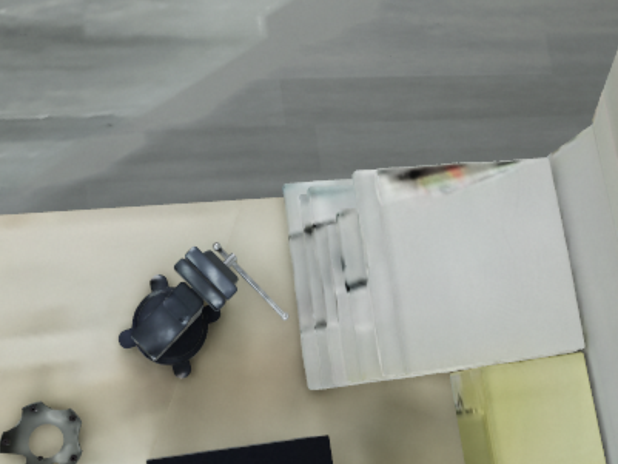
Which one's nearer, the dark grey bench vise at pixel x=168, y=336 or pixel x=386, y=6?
the dark grey bench vise at pixel x=168, y=336
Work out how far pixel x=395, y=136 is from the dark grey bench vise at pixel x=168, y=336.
approximately 1.42 meters
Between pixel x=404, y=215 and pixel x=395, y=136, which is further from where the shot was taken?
pixel x=395, y=136
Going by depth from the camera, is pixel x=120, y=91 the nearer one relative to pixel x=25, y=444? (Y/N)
N
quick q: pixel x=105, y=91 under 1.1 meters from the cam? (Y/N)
N
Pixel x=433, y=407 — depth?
approximately 1.26 meters
